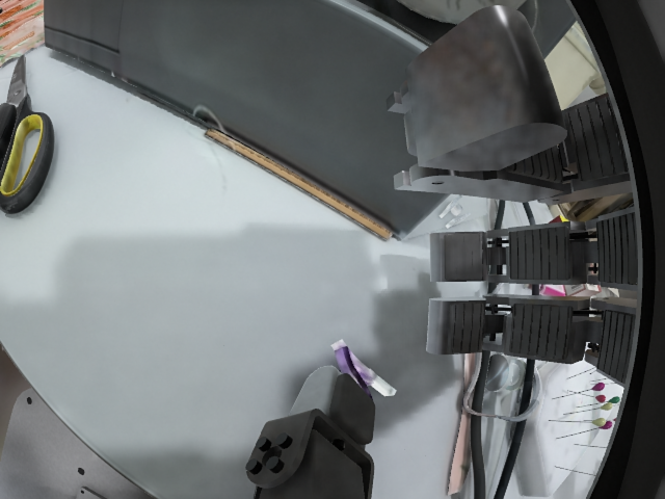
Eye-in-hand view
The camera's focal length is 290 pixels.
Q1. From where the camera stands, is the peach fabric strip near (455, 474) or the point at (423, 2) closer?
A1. The nearer one is the point at (423, 2).

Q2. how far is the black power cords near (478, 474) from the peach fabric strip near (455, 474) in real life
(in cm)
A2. About 1.2 cm apart.

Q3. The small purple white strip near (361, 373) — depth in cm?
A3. Close to 11.5 cm.

